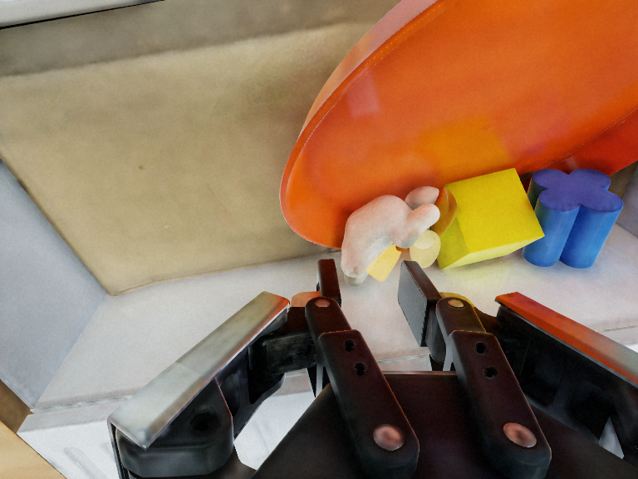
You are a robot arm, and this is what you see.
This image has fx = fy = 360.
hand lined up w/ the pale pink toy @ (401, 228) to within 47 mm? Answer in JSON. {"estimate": true}
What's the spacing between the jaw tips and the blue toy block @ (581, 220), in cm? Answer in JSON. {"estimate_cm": 11.1}
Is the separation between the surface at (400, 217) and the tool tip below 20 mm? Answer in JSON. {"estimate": false}
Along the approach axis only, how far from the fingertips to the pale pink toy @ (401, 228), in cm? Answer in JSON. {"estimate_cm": 1.3}
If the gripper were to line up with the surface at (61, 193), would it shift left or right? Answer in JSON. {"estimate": "left"}
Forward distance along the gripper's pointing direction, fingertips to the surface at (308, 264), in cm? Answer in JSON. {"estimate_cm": 5.9}
